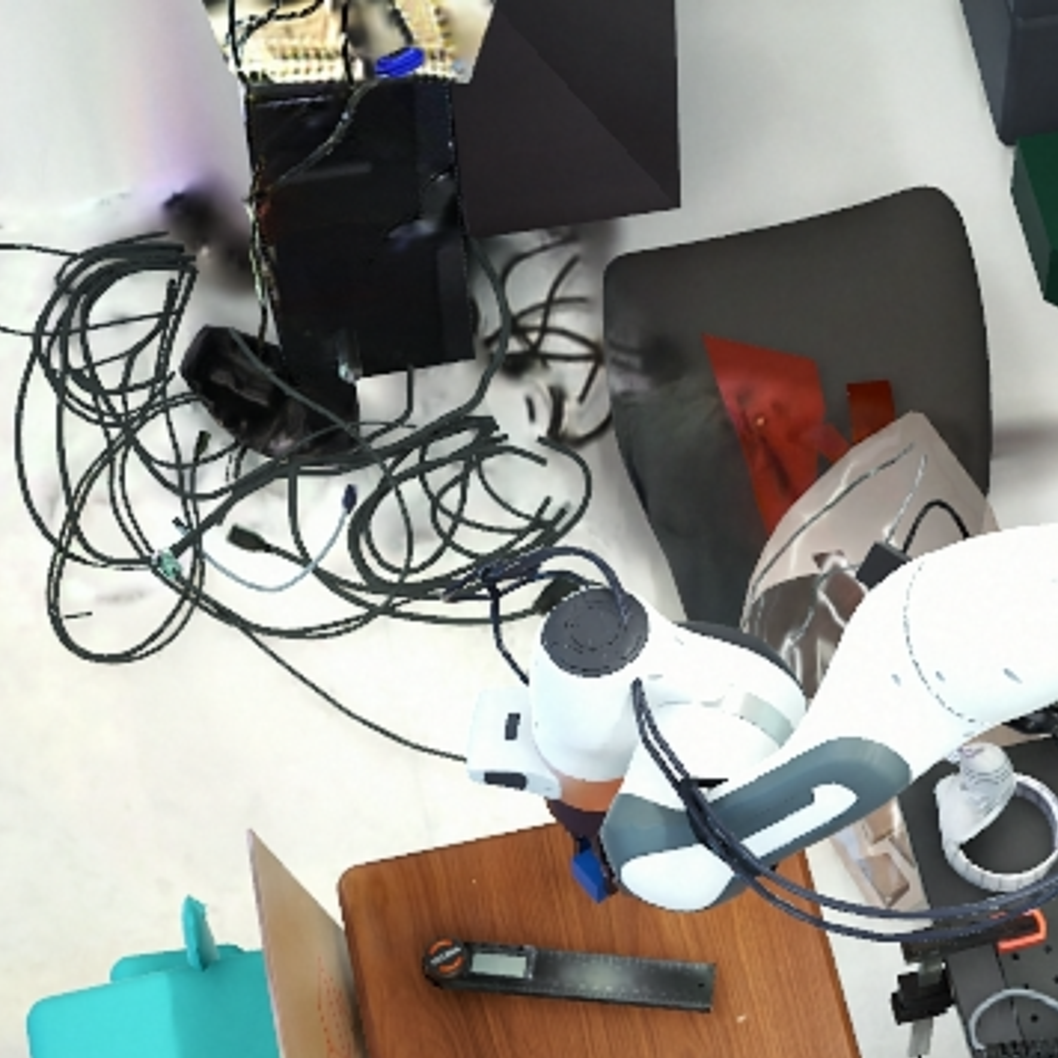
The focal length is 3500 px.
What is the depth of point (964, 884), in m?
2.66
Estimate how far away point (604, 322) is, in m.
3.66
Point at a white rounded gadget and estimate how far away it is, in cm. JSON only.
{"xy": [985, 794], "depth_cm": 261.3}
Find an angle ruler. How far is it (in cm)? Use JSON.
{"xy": [679, 988], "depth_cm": 258.3}
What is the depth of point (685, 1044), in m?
2.57
